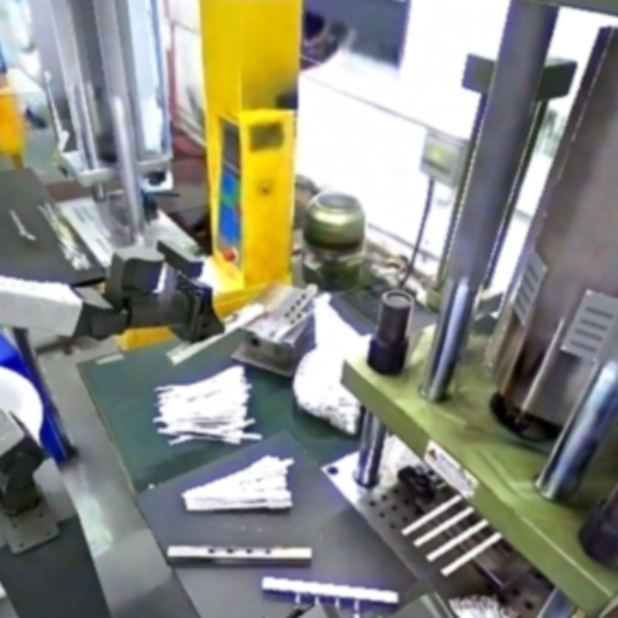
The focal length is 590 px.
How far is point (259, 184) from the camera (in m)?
1.48
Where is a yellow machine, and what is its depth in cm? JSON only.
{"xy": [245, 65], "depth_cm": 129.1}
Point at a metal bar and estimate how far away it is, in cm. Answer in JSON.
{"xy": [173, 557], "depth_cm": 85.6}
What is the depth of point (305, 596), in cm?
82.9
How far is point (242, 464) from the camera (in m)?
1.02
